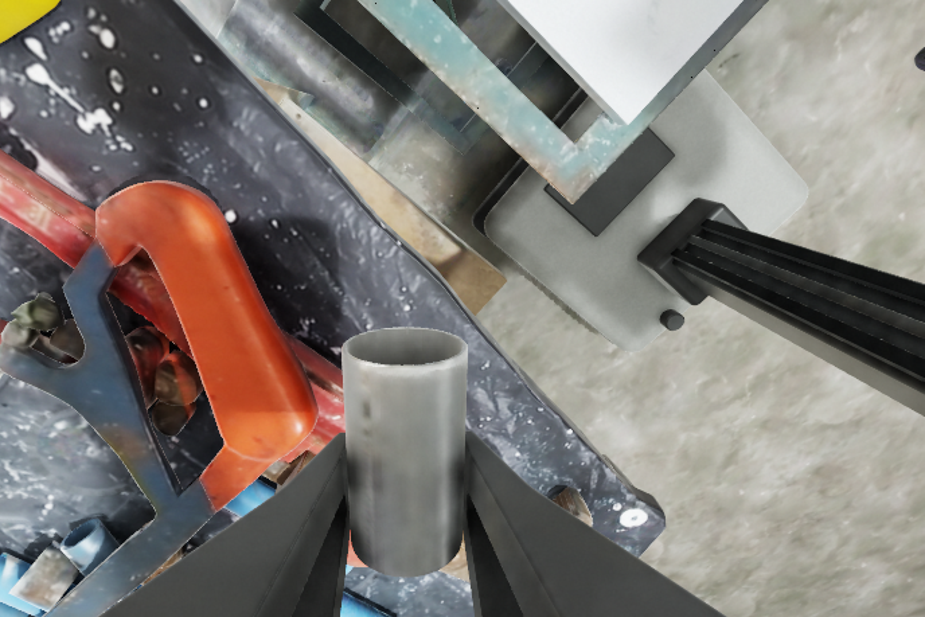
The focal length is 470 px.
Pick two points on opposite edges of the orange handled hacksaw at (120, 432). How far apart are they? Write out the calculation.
True size ≈ 12.7 cm
Opposite edges: (13, 311), (202, 526)
Size in pixels = √((202 − 13)² + (526 − 311)²) = 286 px
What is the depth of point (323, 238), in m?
0.208
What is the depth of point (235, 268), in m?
0.179
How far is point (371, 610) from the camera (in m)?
0.291
